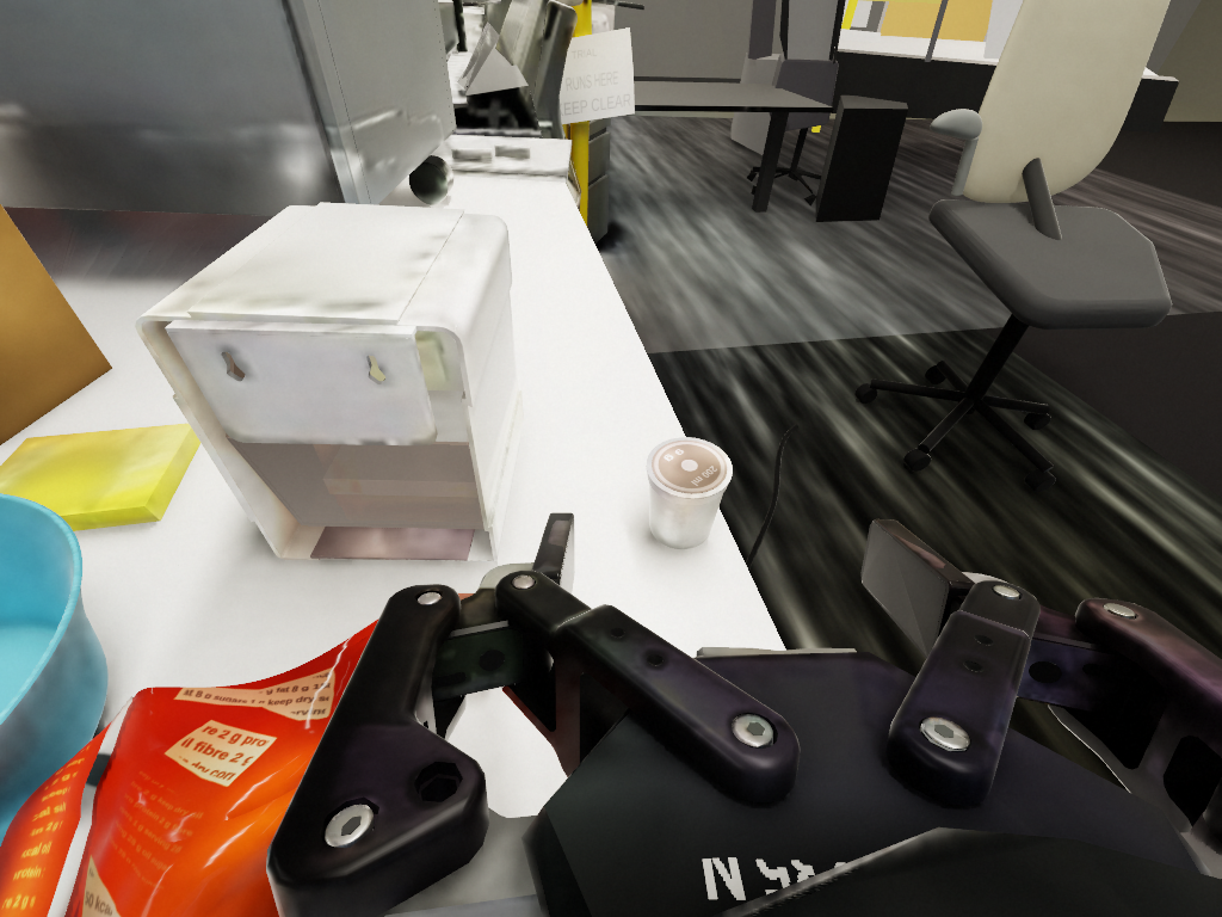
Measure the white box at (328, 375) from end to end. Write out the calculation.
Real span: about 18.0 cm
Edge pixels: (326, 558), (331, 202)
Apparent span = sqrt((331 - 326)^2 + (558 - 202)^2) = 356 px
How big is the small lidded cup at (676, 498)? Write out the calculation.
Real span: about 6.1 cm
Edge pixels: (660, 542), (700, 439)
Apparent span = sqrt((700 - 660)^2 + (542 - 439)^2) = 110 px
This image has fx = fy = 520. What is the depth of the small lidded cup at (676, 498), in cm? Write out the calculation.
Depth = focal length * real span / apparent span = 520 * 6.1 / 110 = 28.8 cm
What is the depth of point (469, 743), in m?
0.21
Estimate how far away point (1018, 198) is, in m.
1.48
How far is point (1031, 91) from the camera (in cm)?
127.6
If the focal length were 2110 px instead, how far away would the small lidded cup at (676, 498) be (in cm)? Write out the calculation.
Depth = focal length * real span / apparent span = 2110 * 6.1 / 110 = 117.0 cm
